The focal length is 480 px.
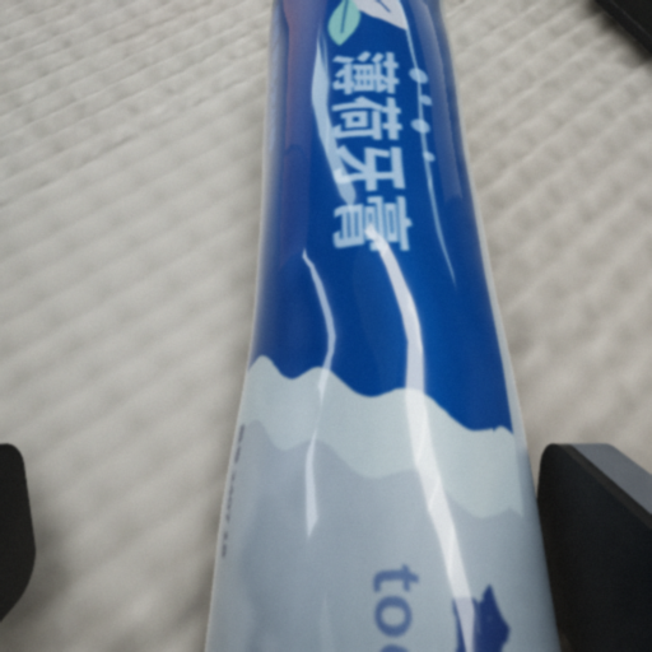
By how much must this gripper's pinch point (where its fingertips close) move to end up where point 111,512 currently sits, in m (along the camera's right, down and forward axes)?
(-0.031, 0.007, 0.016)

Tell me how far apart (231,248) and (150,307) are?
0.87 inches

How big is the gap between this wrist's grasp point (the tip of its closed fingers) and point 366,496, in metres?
0.02

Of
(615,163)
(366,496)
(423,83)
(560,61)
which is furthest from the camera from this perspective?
(560,61)

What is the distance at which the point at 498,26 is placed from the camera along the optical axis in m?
0.15

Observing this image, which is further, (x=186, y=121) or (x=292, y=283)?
(x=186, y=121)

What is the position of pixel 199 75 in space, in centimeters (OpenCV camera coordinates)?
(-3.6, -7.2, 13.8)

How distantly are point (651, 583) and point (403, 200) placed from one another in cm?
5.1

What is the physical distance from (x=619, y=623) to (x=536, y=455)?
1.55 inches

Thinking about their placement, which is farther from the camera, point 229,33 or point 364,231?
point 229,33

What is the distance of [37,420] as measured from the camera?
0.09 meters

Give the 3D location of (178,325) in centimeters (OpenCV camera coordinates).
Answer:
(-3.1, 0.0, 10.1)

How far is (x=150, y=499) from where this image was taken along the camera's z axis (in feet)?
0.28

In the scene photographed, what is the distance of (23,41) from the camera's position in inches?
5.81

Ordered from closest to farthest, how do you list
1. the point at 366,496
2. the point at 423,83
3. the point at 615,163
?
the point at 366,496, the point at 423,83, the point at 615,163

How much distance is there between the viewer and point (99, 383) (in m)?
0.10

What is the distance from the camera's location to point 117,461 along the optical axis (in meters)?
0.09

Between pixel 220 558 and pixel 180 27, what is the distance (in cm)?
15.5

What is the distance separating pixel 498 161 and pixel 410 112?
56 mm

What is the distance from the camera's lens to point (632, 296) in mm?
100

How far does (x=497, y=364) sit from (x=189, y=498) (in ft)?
0.19

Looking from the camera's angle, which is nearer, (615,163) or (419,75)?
(419,75)

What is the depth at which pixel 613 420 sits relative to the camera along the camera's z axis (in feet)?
0.29

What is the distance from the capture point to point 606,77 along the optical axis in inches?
5.35

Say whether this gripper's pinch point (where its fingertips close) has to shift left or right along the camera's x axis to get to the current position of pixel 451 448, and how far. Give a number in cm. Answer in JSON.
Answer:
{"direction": "right", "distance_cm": 2.0}

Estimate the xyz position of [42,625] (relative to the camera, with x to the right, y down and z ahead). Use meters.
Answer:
(-0.044, 0.047, 0.075)

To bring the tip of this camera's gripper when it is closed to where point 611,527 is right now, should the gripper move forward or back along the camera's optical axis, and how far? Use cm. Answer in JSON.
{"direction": "back", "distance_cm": 1.8}
